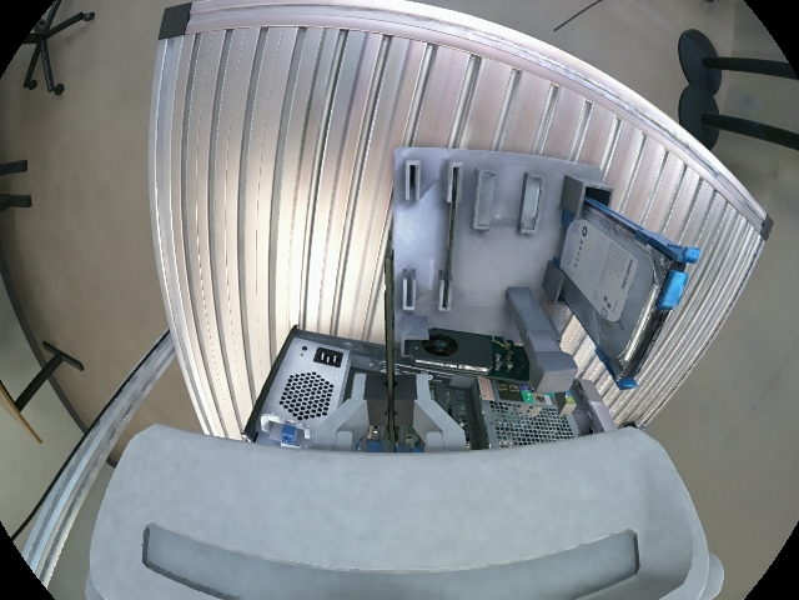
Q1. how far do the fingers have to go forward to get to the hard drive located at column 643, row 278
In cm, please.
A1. 4.6 centimeters in the pointing direction.

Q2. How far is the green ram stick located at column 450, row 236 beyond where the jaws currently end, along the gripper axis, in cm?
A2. Estimated 16.7 centimeters.

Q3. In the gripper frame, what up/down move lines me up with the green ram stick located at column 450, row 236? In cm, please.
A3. You'd move 1.2 centimeters up.

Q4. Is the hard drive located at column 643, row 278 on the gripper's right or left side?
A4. Right, as far as I can tell.

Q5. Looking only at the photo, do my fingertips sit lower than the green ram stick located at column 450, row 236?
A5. Yes.

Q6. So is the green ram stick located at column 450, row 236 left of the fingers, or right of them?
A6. The green ram stick located at column 450, row 236? right.

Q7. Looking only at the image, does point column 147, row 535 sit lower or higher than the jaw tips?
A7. In the image, point column 147, row 535 appears lower than the jaw tips.

